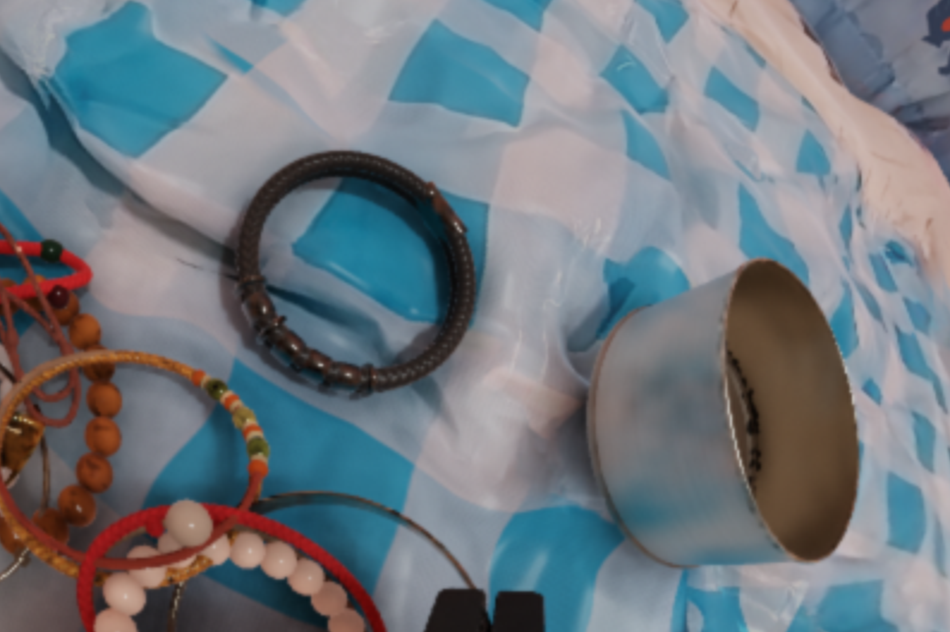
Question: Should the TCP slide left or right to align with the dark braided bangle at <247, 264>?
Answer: left

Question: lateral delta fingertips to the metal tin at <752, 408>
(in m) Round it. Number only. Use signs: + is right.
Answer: +0.10

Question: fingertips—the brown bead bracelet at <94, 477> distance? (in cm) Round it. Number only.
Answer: 10

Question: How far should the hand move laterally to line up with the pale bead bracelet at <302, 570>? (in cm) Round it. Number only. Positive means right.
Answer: -4

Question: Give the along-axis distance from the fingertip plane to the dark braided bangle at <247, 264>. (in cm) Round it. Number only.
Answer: 4

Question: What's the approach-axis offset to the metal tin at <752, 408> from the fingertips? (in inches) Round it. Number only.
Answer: 5

